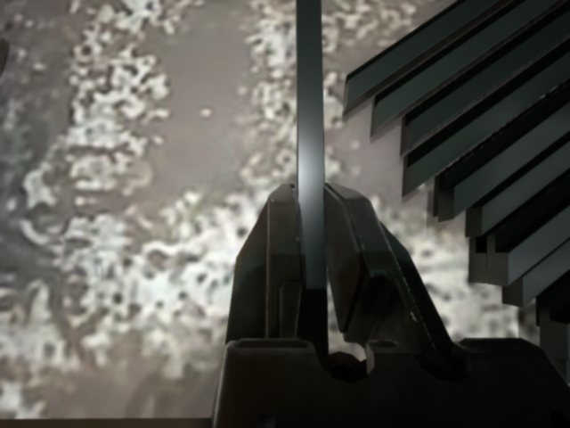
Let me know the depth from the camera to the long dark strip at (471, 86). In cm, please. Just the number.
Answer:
11.3
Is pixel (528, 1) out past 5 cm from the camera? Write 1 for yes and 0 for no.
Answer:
1
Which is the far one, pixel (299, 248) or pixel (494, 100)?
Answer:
pixel (494, 100)
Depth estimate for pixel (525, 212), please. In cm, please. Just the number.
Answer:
10.1
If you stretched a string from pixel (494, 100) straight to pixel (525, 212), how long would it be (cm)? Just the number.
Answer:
4.9
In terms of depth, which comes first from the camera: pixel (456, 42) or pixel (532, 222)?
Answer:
pixel (532, 222)
